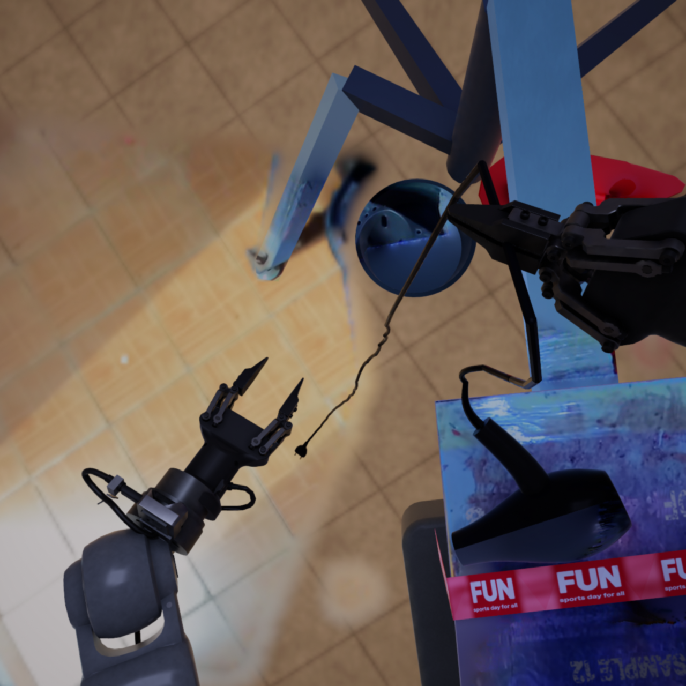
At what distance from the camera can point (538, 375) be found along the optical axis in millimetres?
306

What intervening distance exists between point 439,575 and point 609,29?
4.509 feet

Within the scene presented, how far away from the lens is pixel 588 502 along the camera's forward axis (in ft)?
1.642

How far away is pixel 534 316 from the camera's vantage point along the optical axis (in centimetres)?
26.7

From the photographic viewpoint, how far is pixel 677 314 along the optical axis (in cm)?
26.0

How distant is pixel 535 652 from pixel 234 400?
44.1 cm

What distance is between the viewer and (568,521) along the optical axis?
0.500 m

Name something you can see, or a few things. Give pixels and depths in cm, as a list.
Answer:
- red ribbon strip (576, 590): 57.4 cm
- black handheld blower (527, 520): 52.0 cm
- black cord (472, 415): 55.0 cm

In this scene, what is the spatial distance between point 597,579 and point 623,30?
1.342 metres

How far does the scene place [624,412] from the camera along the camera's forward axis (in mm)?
585

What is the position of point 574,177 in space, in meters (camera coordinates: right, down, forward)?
(0.274, -0.196, 0.626)

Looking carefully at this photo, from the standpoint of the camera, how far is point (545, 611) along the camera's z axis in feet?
1.902

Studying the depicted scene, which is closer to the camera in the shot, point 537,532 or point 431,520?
point 537,532

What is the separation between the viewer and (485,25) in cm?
71.1

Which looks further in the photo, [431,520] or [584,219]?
[431,520]

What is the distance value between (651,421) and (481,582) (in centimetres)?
25.8

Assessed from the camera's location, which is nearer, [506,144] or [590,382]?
[590,382]

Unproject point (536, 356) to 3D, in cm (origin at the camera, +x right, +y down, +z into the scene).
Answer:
(10.6, 0.7, 29.0)
